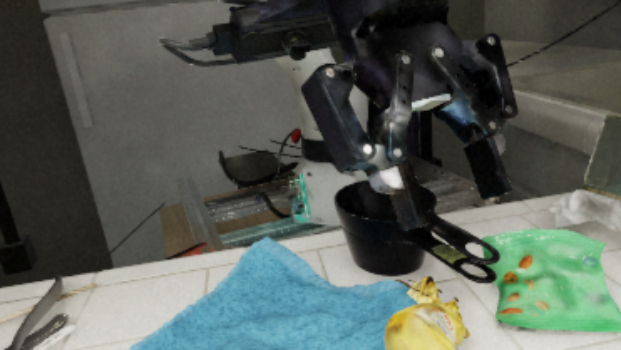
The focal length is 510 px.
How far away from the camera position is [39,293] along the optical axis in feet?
1.662

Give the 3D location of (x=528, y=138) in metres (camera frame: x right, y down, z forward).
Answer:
(0.475, -0.080, 1.102)

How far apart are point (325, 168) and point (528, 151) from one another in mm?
541

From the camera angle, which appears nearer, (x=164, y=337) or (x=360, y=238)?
(x=164, y=337)

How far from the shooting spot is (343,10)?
305 mm

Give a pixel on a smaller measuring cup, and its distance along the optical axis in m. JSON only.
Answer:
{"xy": [415, 253], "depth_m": 0.439}

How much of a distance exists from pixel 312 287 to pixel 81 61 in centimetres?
152.1

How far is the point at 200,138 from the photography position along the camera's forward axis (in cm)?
180.0

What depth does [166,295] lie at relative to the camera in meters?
0.472

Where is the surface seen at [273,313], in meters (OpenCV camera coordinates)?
(-0.030, 0.113, 0.412)

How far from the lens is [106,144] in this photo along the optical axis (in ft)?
5.796

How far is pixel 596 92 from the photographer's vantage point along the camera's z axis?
4.433ft

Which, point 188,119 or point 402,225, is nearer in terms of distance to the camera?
point 402,225

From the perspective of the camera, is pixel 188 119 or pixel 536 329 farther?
pixel 188 119

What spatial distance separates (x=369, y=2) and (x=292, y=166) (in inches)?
30.01

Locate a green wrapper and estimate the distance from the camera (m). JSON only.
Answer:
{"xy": [541, 293], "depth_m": 0.378}

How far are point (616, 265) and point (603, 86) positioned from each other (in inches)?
43.65

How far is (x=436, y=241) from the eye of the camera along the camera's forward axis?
0.420 m

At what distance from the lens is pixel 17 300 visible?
19.69 inches
